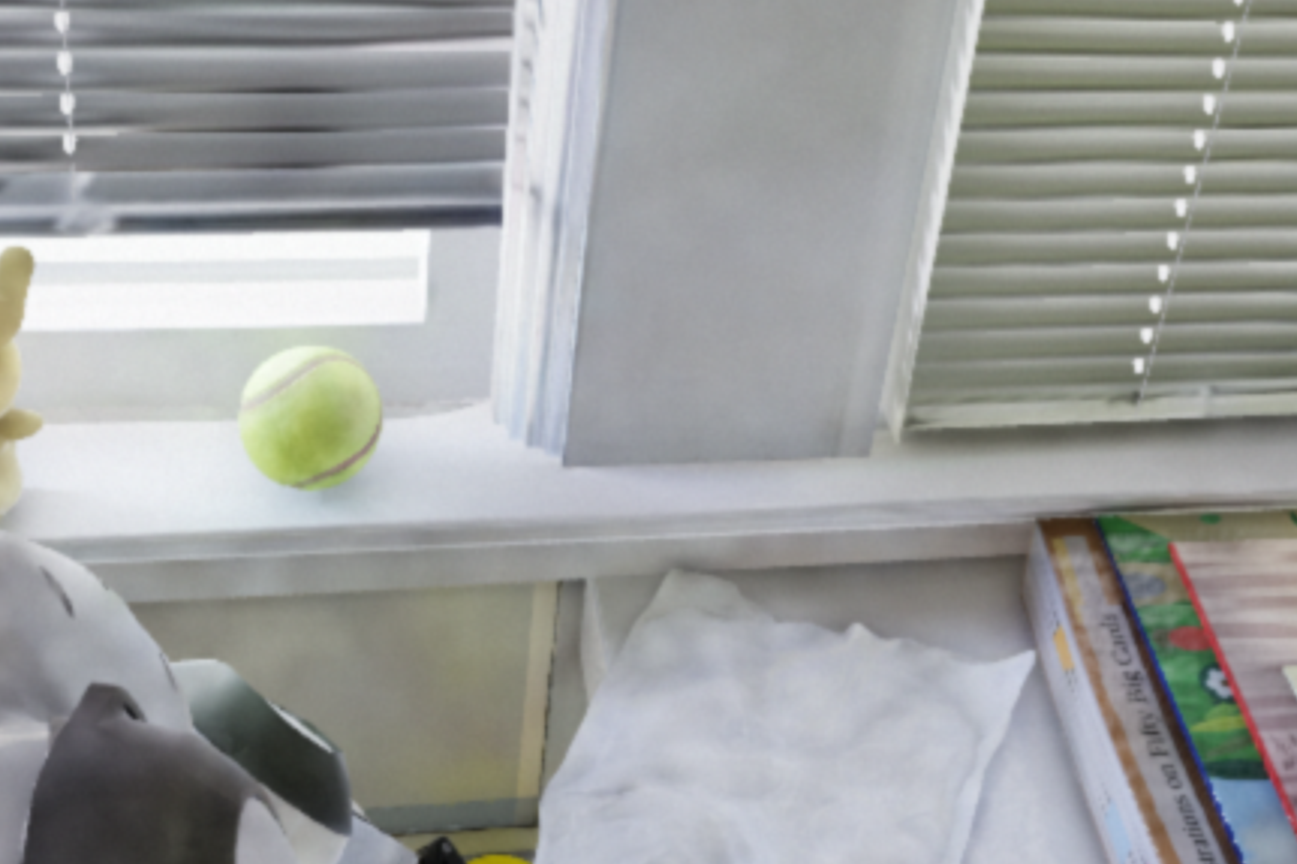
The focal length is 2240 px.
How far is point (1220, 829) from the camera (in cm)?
93.3
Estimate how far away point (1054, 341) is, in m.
1.083
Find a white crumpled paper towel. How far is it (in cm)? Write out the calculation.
Pixel: (738, 757)
Opposite edges: (592, 701), (962, 855)
Size in the image = √((962 − 592)² + (855 − 701)²) = 401 px
True size ≈ 17.8 cm
Distance from the camera = focal length × true size / size in the image = 2240 × 17.8 / 401 = 99.4 cm
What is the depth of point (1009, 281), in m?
1.057
